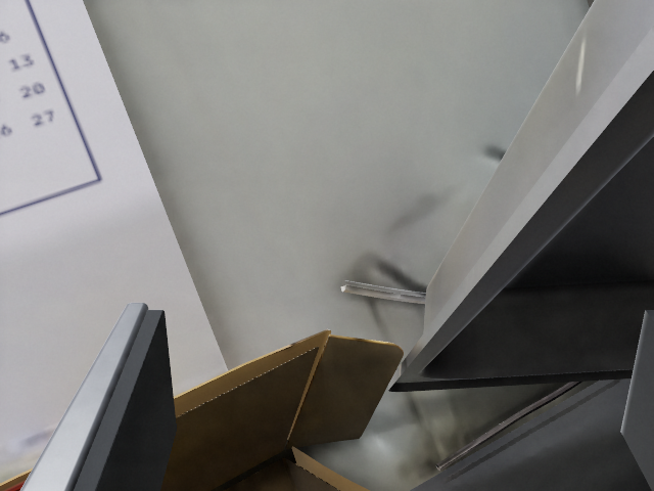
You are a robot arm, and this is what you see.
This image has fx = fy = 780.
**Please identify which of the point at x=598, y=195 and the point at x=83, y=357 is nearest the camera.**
the point at x=598, y=195

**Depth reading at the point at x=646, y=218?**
16 inches

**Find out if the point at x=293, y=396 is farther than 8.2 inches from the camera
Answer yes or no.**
yes

